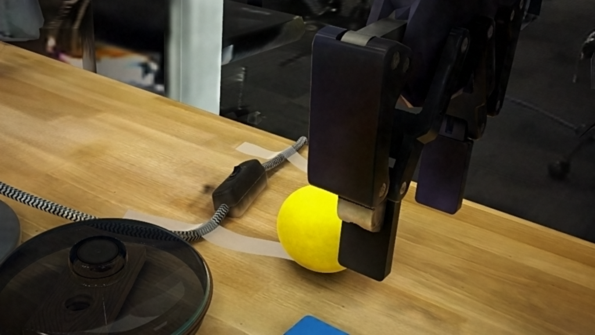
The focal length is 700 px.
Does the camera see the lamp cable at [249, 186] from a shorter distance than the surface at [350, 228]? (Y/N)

N

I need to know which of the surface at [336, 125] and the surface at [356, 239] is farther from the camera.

the surface at [356, 239]

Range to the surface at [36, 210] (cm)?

48.0 centimeters

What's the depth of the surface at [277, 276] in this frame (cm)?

43.0 centimeters

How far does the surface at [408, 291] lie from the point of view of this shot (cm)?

42.6 centimeters

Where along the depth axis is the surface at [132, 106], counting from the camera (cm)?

66.8 centimeters

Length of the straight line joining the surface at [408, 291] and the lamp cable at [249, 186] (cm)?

14.6 centimeters

